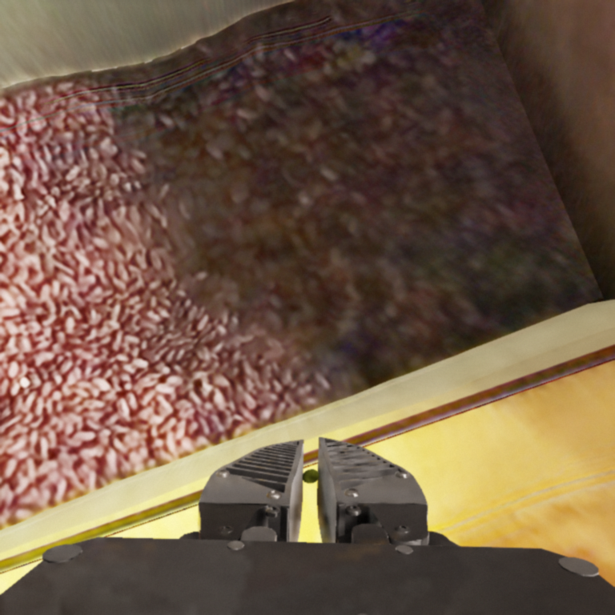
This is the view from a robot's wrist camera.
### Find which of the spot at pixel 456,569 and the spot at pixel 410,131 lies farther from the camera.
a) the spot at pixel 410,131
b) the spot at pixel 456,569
a

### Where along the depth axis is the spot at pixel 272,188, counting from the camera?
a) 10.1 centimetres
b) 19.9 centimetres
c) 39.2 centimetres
c

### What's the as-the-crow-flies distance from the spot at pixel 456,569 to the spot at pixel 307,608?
2.2 centimetres.

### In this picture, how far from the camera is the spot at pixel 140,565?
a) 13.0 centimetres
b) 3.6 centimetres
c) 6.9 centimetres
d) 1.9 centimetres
c

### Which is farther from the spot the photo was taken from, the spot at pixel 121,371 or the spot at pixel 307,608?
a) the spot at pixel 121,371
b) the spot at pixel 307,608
a

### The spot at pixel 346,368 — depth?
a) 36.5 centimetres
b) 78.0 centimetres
a

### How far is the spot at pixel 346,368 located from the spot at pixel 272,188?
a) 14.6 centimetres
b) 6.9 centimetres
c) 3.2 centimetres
a

